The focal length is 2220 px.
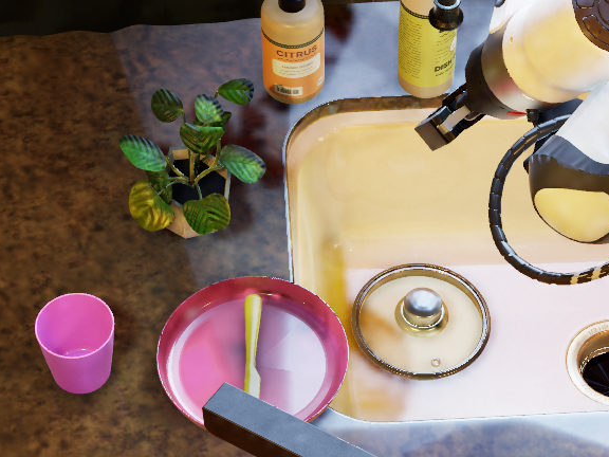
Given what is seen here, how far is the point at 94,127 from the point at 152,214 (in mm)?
218

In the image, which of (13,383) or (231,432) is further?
(13,383)

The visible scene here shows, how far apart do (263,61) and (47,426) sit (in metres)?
0.474

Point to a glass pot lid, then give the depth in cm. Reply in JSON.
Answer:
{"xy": [454, 329], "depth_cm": 244.9}

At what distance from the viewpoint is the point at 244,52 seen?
243.5cm

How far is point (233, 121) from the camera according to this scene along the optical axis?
7.795 feet

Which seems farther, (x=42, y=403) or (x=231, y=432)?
(x=42, y=403)

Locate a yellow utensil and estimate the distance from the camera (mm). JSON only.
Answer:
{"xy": [252, 299], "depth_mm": 2218}

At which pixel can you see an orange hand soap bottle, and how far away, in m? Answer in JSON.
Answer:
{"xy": [288, 67], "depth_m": 2.334}

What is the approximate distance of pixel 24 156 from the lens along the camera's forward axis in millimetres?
2350

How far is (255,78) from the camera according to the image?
7.913 ft

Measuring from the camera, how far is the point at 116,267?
7.416 feet

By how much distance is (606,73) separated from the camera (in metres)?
1.773

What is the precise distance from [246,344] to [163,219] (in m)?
0.148

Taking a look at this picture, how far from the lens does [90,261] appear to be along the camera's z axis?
2.265 m

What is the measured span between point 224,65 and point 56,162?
0.725ft

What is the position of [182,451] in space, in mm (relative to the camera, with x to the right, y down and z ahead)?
(-117, 213, 2127)

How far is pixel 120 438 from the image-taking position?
7.009ft

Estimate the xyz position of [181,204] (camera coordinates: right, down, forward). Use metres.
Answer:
(-0.124, -0.024, 2.229)

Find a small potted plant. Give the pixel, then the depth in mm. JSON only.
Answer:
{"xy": [205, 205], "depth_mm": 2195}

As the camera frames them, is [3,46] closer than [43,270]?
No
